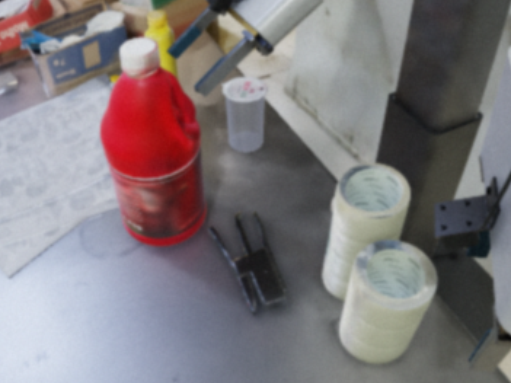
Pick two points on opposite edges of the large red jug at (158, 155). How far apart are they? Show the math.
Physical size: about 12.5 cm
Opposite edges: (109, 167), (200, 146)
Apparent size = sqrt((200 - 109)^2 + (167 - 146)^2) = 93 px
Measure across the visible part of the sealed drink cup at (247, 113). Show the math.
Physical size: about 13.0 cm
Opposite edges: (243, 77), (252, 151)
Apparent size = sqrt((252 - 243)^2 + (151 - 77)^2) = 75 px
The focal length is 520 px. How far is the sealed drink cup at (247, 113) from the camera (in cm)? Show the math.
Depth = focal length * physical size / apparent size = 520 * 13.0 / 75 = 90.1 cm
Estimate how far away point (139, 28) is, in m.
1.090
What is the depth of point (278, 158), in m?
0.904
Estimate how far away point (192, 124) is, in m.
0.681
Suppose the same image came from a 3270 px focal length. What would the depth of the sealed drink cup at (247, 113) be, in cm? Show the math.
Depth = focal length * physical size / apparent size = 3270 * 13.0 / 75 = 566.8 cm
